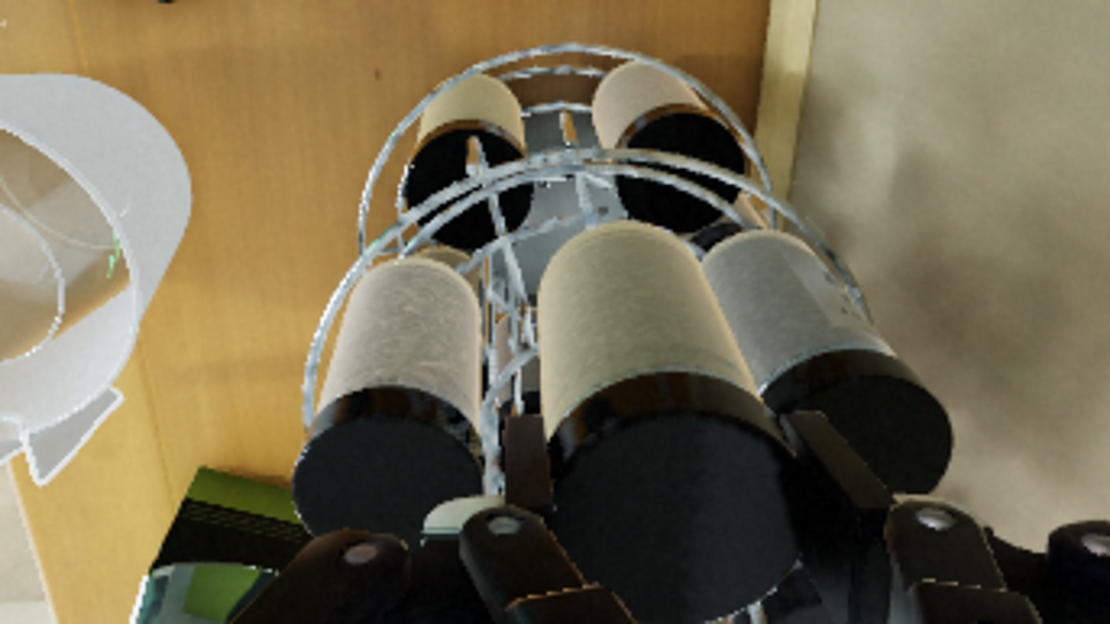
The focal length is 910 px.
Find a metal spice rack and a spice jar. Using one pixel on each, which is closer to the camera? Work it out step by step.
Metal spice rack: pixel (555, 143), depth ≈ 41.2 cm
Spice jar: pixel (402, 302), depth ≈ 25.5 cm
Compare the depths: 25.5 < 41.2
Closer: spice jar
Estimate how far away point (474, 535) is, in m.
0.118
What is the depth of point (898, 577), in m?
0.112
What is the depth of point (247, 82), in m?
0.404
